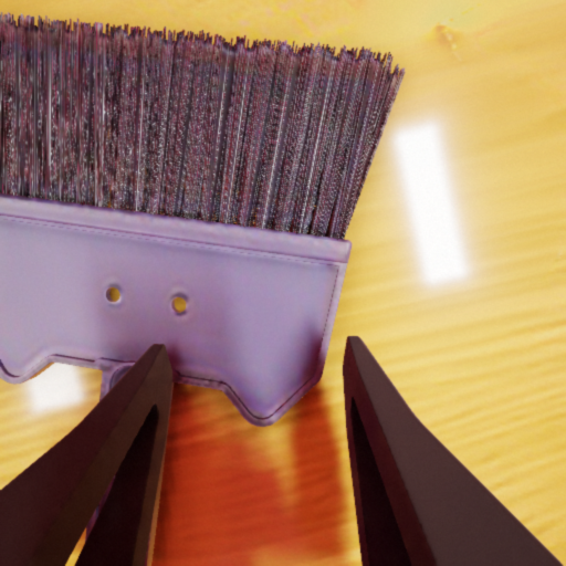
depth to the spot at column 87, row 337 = 16.0cm
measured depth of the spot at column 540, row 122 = 14.6cm
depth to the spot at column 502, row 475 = 15.8cm
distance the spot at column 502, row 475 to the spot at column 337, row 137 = 13.7cm
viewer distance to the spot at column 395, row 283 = 15.5cm
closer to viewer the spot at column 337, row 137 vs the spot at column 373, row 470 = the spot at column 373, row 470
